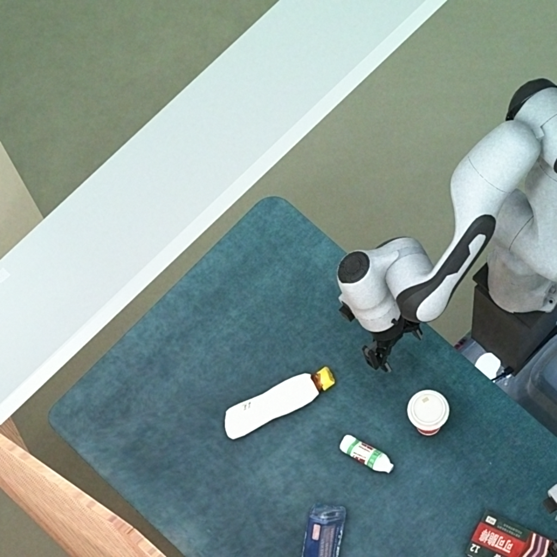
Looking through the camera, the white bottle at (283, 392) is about 4.04 m away.
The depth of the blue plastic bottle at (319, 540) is 3.93 m.
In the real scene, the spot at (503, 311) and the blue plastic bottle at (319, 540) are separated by 0.66 m, point to point.
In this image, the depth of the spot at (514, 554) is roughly 3.93 m.
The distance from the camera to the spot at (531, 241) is 3.74 m.
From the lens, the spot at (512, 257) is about 3.88 m away.
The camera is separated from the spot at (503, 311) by 4.12 m.
